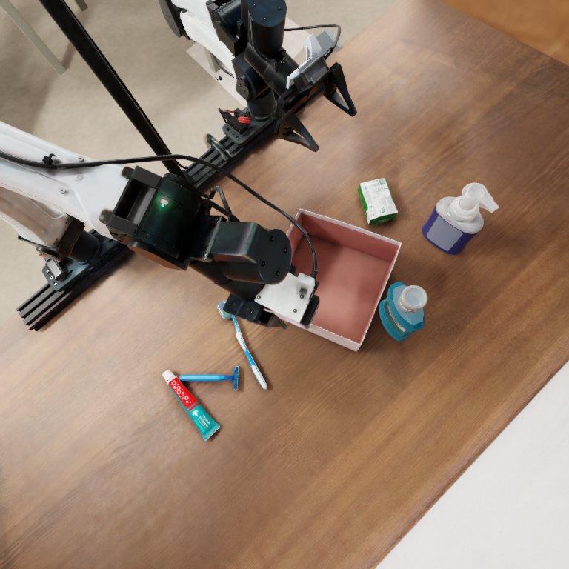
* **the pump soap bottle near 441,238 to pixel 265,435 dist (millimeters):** 475
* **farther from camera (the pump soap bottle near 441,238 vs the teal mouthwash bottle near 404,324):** pump soap bottle
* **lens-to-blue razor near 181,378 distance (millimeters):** 625
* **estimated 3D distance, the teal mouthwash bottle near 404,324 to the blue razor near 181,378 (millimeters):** 411
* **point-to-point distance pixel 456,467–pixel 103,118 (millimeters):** 2242
